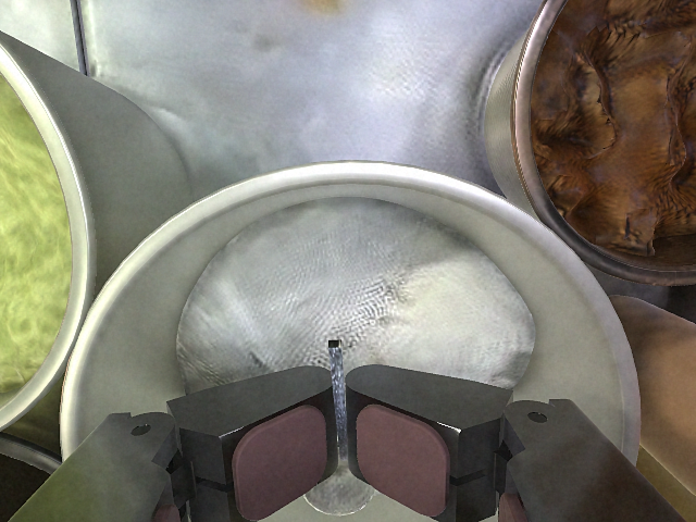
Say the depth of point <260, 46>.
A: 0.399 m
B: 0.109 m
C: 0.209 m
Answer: C
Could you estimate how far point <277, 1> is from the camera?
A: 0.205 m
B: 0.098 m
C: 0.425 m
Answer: A
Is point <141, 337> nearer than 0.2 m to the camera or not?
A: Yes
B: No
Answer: A
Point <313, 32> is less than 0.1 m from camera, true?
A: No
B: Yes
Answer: A
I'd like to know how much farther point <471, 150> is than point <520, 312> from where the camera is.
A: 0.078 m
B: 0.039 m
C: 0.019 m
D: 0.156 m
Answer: B
